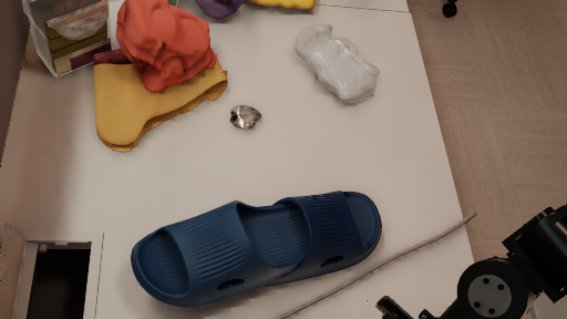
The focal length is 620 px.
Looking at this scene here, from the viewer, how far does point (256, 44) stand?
3.633ft

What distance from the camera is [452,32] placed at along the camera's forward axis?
2.354 m

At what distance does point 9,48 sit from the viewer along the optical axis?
886mm

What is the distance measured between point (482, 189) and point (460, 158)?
0.412 feet

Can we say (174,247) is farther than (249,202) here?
No

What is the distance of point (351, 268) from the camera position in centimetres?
89.5

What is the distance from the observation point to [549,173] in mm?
2049

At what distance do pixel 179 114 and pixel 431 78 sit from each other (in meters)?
1.409

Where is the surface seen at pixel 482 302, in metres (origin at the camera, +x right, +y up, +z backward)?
(0.181, -0.130, -0.561)

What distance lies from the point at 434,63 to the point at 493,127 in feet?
1.050

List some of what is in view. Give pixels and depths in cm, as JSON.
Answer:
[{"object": "red cloth", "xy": [169, 38], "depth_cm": 93.4}, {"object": "blue slipper", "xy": [174, 270], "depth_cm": 78.6}, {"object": "white packet", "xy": [340, 58], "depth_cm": 107.1}, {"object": "cable", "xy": [333, 290], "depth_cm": 86.3}]

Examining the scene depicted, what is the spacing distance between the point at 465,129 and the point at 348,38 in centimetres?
106.7

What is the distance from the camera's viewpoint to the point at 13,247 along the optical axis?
79.8 cm

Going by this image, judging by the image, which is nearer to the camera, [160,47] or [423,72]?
[160,47]

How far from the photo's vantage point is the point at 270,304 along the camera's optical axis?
844 millimetres

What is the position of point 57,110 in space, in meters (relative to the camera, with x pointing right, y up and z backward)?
(-0.352, 0.077, -0.958)

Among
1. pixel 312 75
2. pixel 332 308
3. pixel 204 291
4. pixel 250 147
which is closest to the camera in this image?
pixel 204 291

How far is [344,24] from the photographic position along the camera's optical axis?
3.858 ft
